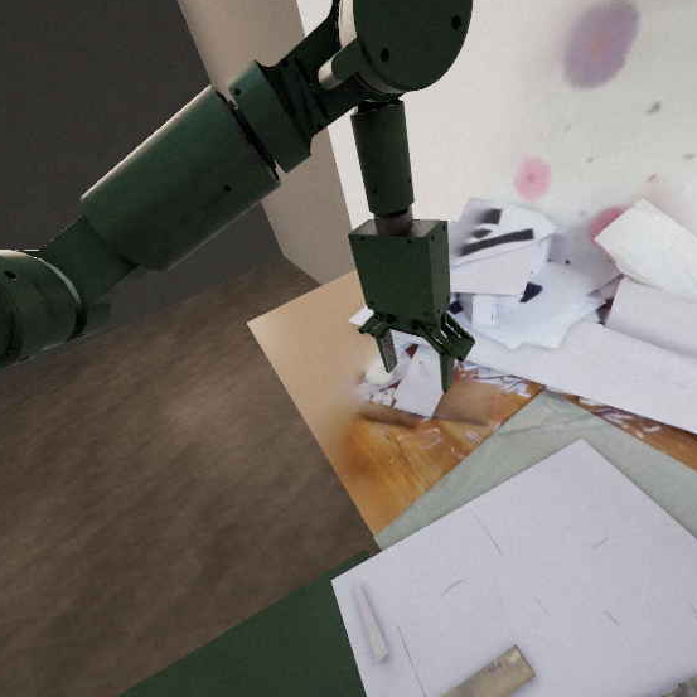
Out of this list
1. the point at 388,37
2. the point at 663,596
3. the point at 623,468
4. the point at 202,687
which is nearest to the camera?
the point at 388,37

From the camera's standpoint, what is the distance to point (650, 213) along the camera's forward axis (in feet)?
1.356

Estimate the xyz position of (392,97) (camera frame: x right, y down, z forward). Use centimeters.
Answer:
(3.1, -16.2, 19.8)

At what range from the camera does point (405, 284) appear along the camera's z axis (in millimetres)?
307

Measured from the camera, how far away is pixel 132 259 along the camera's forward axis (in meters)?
0.215

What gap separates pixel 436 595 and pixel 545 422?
23.2 cm

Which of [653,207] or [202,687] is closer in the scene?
[653,207]

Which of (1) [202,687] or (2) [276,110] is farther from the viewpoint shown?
(1) [202,687]

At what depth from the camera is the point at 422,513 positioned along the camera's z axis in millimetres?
322

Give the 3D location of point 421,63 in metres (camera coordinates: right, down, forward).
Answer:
(0.037, -0.135, 0.145)

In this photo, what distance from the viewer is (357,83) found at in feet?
0.627

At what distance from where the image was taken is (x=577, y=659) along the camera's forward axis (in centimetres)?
21.1

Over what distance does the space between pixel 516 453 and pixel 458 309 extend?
0.887ft

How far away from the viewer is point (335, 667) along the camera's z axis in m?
0.519

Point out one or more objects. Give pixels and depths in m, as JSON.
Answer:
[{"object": "white foam board", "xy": [635, 580], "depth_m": 0.231}]

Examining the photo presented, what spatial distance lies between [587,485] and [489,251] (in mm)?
368

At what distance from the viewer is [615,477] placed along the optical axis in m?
0.290

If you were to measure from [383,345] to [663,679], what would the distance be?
14.51 inches
